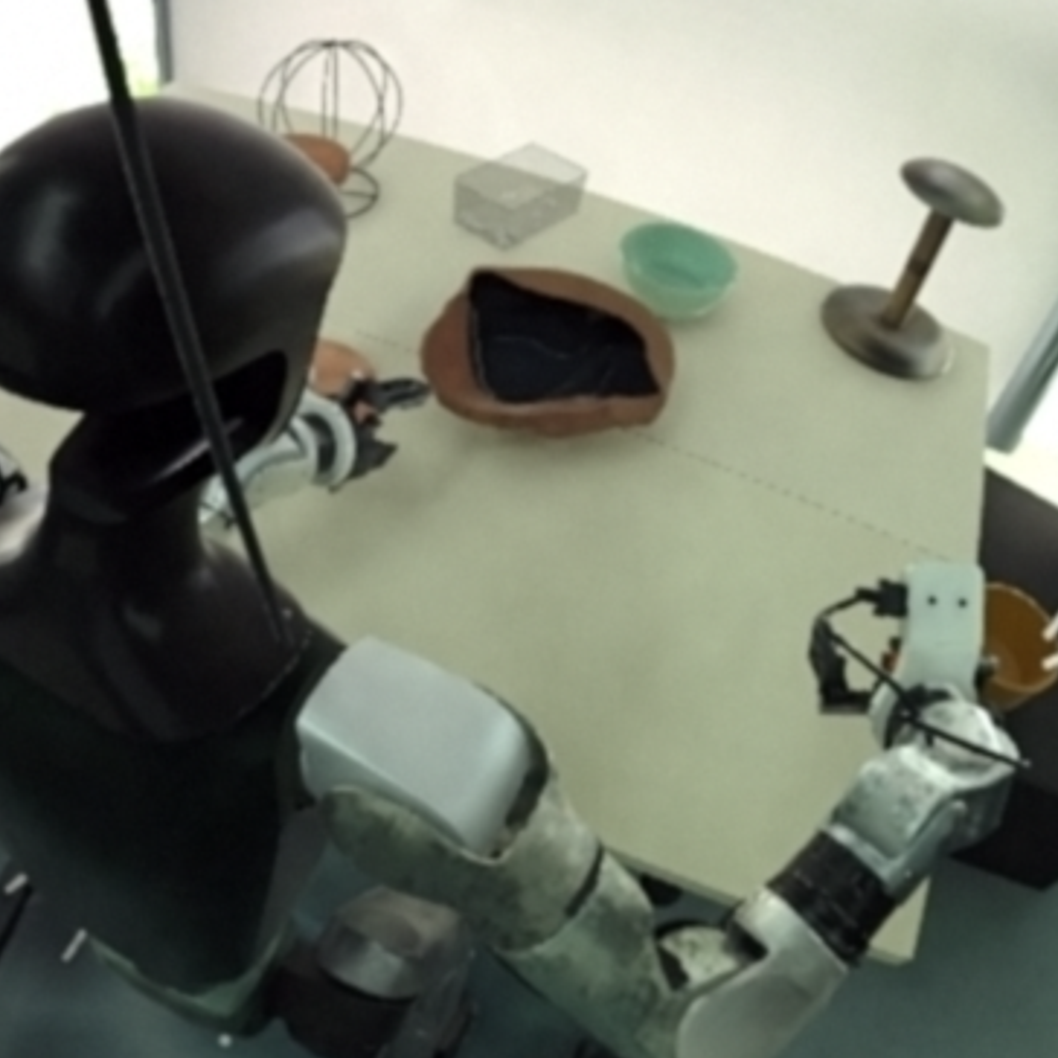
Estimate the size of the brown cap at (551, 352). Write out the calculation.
Real size ≈ 23.1 cm
Opposite edges: (424, 330), (674, 374)
Apparent size = √((674 − 424)² + (374 − 330)²) = 254 px
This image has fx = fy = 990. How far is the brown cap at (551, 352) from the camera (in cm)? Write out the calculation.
Distance = focal length × real size ÷ apparent size = 990 × 23.1 ÷ 254 = 90.0 cm
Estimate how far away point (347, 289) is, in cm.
100.7
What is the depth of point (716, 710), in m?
0.75
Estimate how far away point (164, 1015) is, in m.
1.23
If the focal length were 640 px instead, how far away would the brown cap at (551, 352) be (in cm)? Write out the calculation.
Distance = focal length × real size ÷ apparent size = 640 × 23.1 ÷ 254 = 58.2 cm
